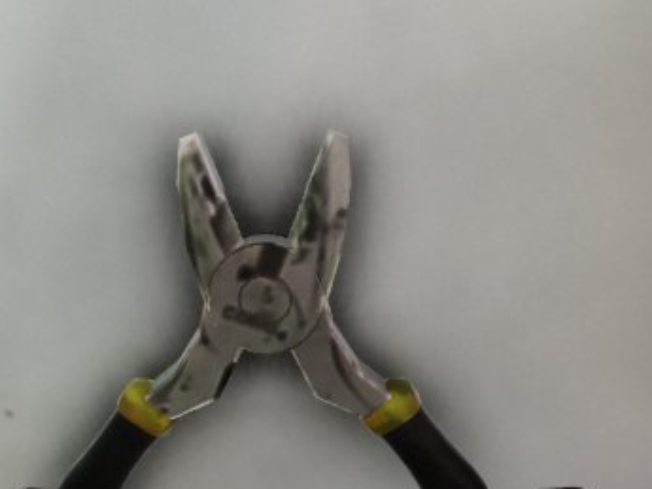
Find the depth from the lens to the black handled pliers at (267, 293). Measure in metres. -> 0.146
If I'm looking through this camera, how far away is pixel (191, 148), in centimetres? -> 14.0
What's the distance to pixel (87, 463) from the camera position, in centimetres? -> 15.3
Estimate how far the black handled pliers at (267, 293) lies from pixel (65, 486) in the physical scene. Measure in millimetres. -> 67
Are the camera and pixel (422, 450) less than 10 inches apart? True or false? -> True
